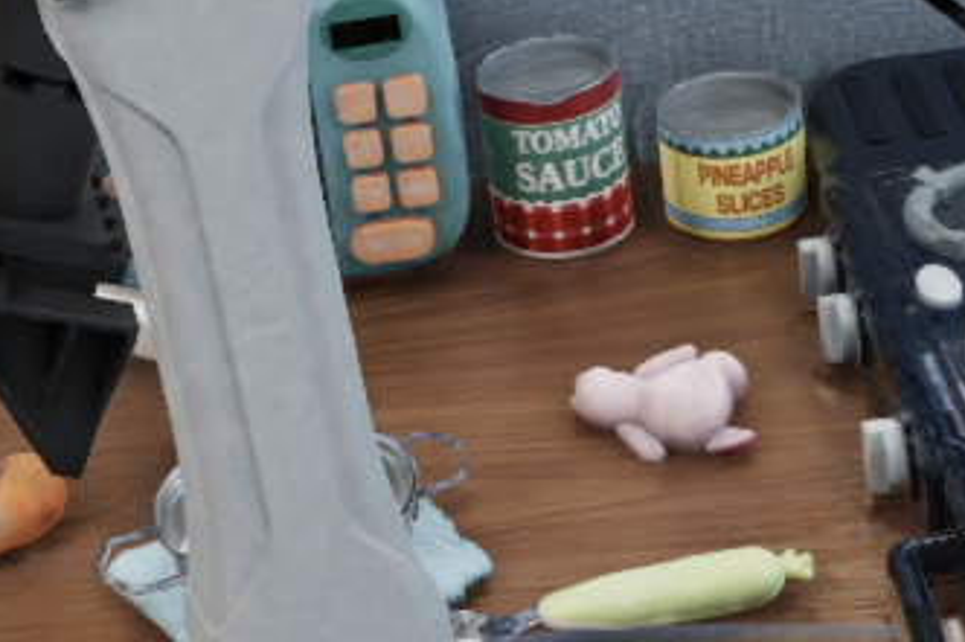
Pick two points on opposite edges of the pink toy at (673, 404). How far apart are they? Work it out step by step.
Physical size ≈ 6.8 cm
Edge pixels: (575, 415), (740, 397)
Apparent size = sqrt((740 - 575)^2 + (415 - 397)^2) = 166 px
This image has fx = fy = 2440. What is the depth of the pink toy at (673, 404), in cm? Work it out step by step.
Depth = focal length * physical size / apparent size = 2440 * 6.8 / 166 = 100.0 cm
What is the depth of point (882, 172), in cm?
105.8
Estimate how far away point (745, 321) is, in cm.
104.6
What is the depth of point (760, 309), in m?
1.053
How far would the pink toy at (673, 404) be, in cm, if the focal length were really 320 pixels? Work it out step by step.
Depth = focal length * physical size / apparent size = 320 * 6.8 / 166 = 13.1 cm
